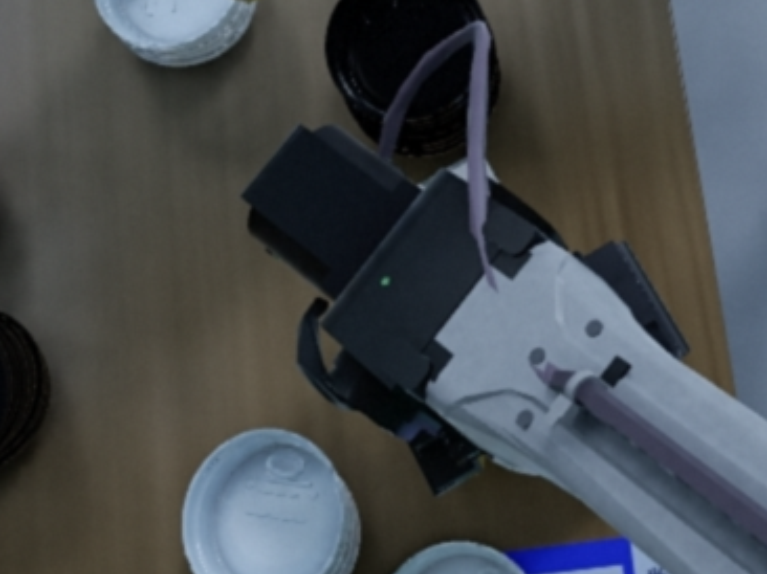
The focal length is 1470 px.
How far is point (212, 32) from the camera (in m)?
0.766
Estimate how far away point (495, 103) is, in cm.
76.5
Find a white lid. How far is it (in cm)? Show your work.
Location: (292, 531)
Edge pixels: (182, 518), (345, 518)
Span in pixels = 345 - 182 = 163 px
True span ~ 7.9 cm
Depth = focal length * true span / span in pixels = 1470 * 7.9 / 163 = 71.2 cm
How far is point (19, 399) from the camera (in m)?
0.745
